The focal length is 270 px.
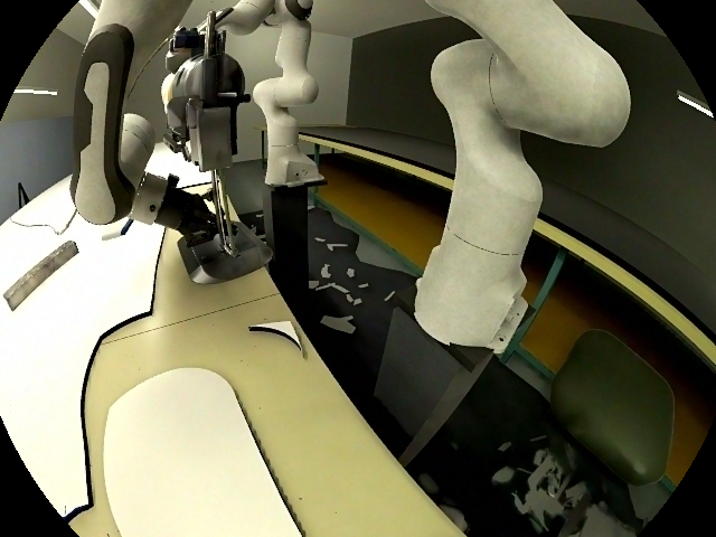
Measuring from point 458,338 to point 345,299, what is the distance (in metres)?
1.371

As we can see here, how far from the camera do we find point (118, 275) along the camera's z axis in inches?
15.06

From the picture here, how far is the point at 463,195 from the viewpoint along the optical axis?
27.0 centimetres

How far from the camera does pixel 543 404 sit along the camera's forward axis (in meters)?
1.035

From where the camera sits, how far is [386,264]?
2.097 metres

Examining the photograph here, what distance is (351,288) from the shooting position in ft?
5.798

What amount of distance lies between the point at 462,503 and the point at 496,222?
1.063m

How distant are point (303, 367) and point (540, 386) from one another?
58.80 inches

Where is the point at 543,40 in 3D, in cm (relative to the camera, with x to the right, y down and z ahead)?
(14.5, -17.8, 11.6)

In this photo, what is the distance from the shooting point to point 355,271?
1.942m

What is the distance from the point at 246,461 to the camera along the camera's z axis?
7.45 inches

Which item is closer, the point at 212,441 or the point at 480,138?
the point at 212,441

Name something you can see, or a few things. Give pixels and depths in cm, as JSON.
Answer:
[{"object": "grey metal bar", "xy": [56, 263], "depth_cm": 35.4}, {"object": "white blue-edged offcut", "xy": [291, 333], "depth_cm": 33.2}]

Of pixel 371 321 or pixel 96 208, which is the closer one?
pixel 96 208

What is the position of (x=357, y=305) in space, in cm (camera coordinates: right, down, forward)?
(-0.3, 22.9, 162.0)

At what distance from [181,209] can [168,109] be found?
0.179 m

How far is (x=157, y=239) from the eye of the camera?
1.667ft

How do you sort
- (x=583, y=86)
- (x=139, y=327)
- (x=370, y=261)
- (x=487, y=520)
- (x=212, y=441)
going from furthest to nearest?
1. (x=370, y=261)
2. (x=487, y=520)
3. (x=139, y=327)
4. (x=212, y=441)
5. (x=583, y=86)
